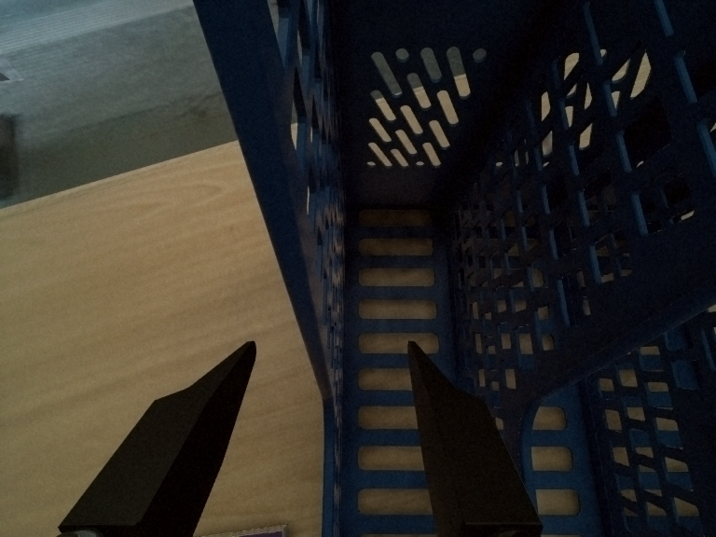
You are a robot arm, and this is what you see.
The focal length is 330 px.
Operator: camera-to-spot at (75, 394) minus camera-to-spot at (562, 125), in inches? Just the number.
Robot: 4.6
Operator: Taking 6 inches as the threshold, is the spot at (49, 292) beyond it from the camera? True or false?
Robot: true
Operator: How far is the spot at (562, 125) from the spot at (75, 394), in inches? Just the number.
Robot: 12.5
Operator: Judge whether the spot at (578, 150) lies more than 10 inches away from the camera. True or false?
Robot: false
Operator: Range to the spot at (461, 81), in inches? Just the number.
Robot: 11.9
